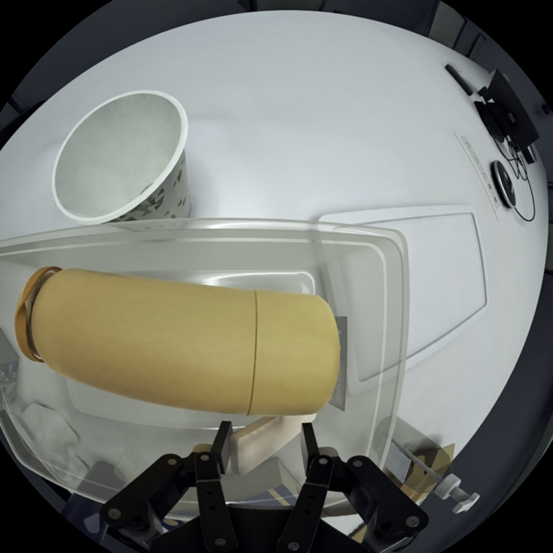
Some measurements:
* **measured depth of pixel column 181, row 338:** 0.104m
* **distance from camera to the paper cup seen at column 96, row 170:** 0.109m
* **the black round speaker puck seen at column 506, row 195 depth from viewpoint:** 0.303m
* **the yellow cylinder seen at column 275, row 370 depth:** 0.108m
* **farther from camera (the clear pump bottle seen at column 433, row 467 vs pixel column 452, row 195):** Pixel column 452, row 195
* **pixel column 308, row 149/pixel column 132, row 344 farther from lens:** Pixel column 308, row 149
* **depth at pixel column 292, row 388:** 0.110m
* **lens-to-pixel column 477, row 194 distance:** 0.296m
